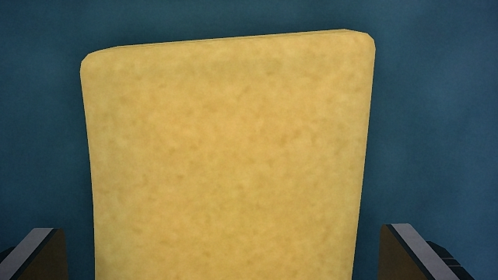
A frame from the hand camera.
Q1. From the fingertips, how far forward (along the gripper axis) is point (x=491, y=81) in cm? A rough figure will do. Say it as you would aloud.
A1. two centimetres

Q2. To get my fingers lined up with point (x=469, y=263), which way and how far do I move sideways in cm? A rough figure will do. Say it as you would aloud.
A2. eight centimetres to the right

Q3. Tell me the sideways distance I'd have to cover to line up with point (x=69, y=189). (Unit: cm) A rough figure will do. Say it as you would aloud.
A3. five centimetres to the left

Q4. What planar nudge makes the fingers point straight at point (x=491, y=81) in cm? A rough figure will do. Say it as you would aloud.
A4. eight centimetres to the right, then five centimetres up

